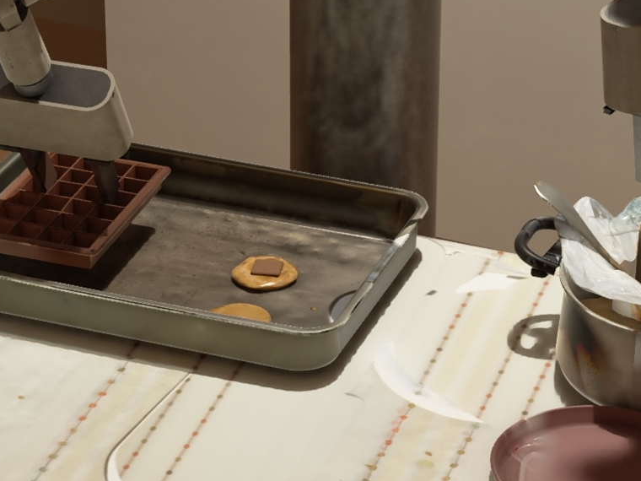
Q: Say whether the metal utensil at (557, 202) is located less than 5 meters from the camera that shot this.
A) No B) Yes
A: B
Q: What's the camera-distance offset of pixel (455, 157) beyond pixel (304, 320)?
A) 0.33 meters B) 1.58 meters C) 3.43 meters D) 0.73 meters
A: B
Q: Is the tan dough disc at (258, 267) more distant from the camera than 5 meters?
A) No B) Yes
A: A
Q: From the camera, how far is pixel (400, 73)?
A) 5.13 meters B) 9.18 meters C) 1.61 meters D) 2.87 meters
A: D
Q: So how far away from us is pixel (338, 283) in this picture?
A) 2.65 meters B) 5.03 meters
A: A
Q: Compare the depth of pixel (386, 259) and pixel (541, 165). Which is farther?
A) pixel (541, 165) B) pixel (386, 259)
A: A
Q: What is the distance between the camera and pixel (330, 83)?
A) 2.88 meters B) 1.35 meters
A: A
